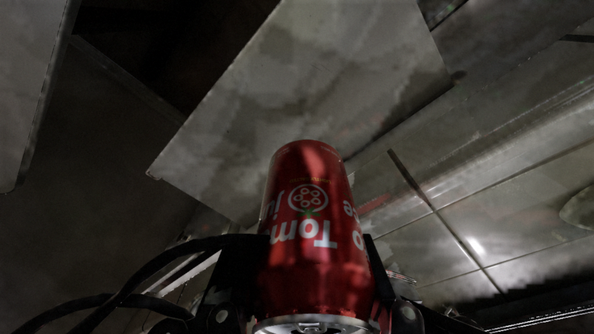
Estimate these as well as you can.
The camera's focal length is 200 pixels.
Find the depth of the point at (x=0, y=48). approx. 292mm
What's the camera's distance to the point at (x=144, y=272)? approx. 82mm
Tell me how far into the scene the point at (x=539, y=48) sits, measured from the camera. approx. 180mm
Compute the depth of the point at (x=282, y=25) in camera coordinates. approx. 196mm
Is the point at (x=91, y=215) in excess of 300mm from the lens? yes
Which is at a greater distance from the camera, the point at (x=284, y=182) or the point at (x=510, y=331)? the point at (x=510, y=331)
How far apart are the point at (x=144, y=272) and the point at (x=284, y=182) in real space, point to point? approx. 77mm
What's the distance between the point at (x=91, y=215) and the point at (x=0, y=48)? approx. 479mm
